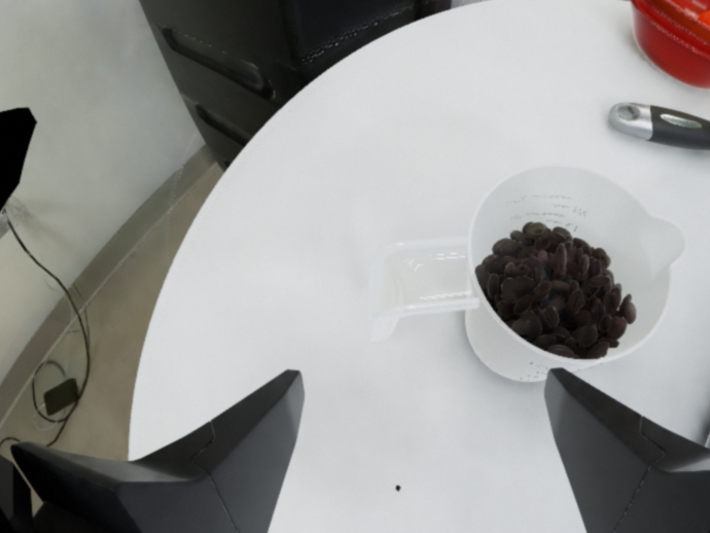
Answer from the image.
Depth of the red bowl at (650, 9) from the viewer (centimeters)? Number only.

23.1

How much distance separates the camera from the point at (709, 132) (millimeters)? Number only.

209

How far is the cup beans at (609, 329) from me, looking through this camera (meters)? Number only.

0.139

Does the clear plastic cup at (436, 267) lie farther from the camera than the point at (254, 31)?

Nope

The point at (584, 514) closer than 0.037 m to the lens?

Nope

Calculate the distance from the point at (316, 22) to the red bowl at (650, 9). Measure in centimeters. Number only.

35.9

